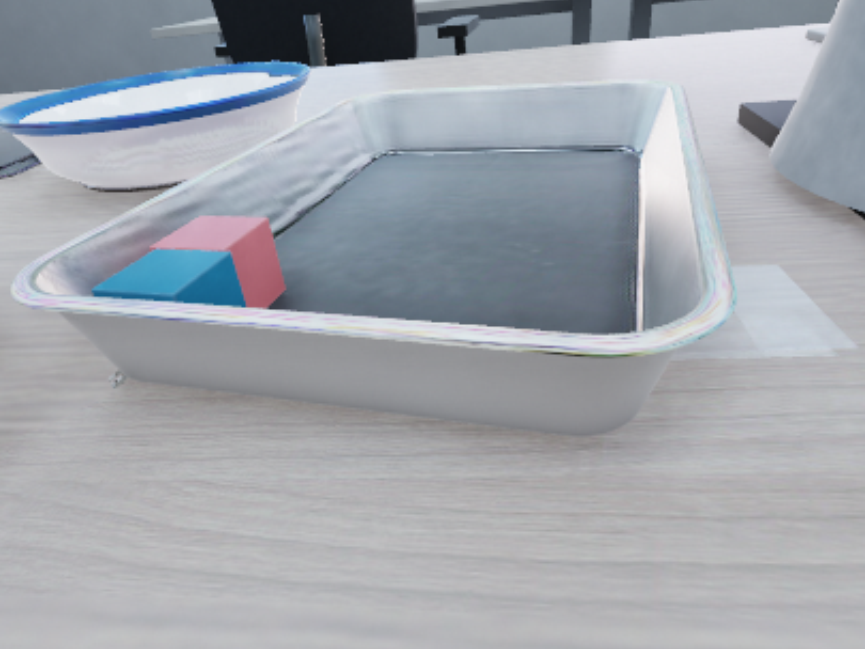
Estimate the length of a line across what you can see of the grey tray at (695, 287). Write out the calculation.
Real span ≈ 12.9 cm
Edge pixels: (10, 286), (728, 252)
Apparent span = √((728 − 10)² + (286 − 252)²) = 719 px
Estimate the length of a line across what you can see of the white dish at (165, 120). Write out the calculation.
Real span ≈ 11.1 cm
Edge pixels: (34, 151), (296, 107)
Apparent span = √((296 − 34)² + (151 − 107)²) = 266 px
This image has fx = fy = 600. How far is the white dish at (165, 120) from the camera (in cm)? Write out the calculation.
Distance from the camera = focal length × real span / apparent span = 600 × 11.1 / 266 = 25.0 cm
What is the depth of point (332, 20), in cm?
132.4
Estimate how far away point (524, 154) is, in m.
0.245
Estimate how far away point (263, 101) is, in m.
0.253
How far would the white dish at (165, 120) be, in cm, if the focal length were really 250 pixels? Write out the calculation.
Distance from the camera = focal length × real span / apparent span = 250 × 11.1 / 266 = 10.4 cm
